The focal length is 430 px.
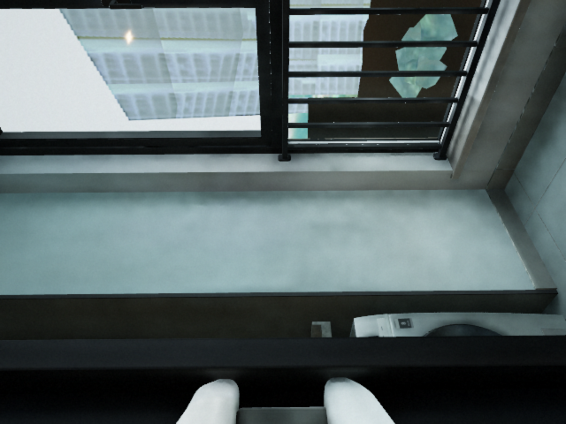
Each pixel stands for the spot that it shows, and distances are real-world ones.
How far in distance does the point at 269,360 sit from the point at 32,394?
0.059 metres

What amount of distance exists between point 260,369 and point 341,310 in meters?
1.753

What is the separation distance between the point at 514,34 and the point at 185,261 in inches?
61.00

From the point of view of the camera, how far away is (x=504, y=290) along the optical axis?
172.1 cm

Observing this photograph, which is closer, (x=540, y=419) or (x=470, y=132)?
(x=540, y=419)

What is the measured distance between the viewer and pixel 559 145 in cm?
169.9

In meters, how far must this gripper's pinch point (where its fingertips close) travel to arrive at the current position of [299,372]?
0.007

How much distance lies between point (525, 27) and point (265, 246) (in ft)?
4.290

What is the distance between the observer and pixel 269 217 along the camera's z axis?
200.0cm

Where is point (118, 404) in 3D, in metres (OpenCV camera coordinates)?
(-0.040, 0.046, 0.102)

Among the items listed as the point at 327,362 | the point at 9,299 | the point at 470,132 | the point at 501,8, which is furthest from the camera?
the point at 470,132

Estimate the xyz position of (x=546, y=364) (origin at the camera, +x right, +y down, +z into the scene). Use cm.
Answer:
(5.9, 3.4, 9.6)

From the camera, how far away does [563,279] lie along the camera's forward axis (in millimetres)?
1677

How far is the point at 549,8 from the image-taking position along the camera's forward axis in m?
1.497

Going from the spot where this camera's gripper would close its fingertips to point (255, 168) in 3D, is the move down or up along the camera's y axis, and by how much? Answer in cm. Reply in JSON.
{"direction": "up", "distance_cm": 25.2}

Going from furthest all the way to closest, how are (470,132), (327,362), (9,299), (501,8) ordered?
(470,132), (9,299), (501,8), (327,362)

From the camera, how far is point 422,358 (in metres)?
0.097

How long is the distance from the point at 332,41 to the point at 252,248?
917mm

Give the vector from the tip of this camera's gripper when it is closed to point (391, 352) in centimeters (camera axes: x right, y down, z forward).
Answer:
(2.5, -0.9, 0.4)

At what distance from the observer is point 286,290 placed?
1.723 metres

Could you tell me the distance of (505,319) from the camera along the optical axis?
160.4 centimetres

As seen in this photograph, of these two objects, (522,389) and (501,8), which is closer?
(522,389)

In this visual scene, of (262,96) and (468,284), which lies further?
(262,96)

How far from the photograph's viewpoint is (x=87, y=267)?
180.3cm

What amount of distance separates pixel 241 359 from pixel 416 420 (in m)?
0.043

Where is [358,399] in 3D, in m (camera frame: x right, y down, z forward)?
(0.015, 0.038, 0.087)

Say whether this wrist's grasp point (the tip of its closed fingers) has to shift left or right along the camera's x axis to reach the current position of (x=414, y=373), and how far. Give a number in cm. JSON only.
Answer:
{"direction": "right", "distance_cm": 3.0}
